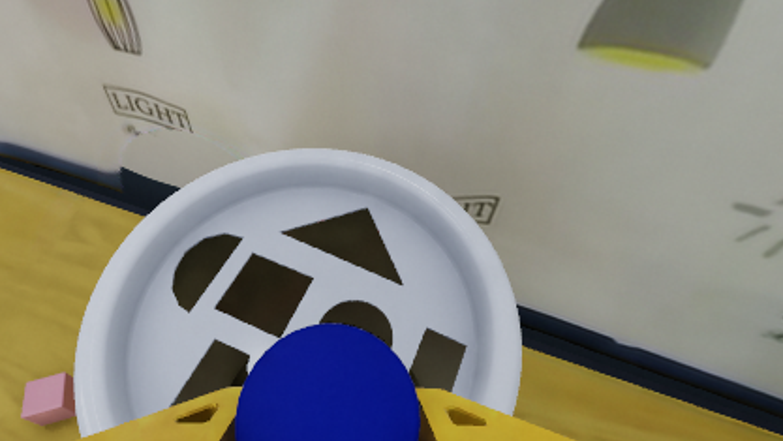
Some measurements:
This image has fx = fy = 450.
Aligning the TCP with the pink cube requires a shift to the left.
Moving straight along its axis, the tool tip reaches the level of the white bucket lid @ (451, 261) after 5 in.
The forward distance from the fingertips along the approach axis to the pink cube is 8 in.
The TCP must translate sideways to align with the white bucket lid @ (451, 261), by 2 in right.
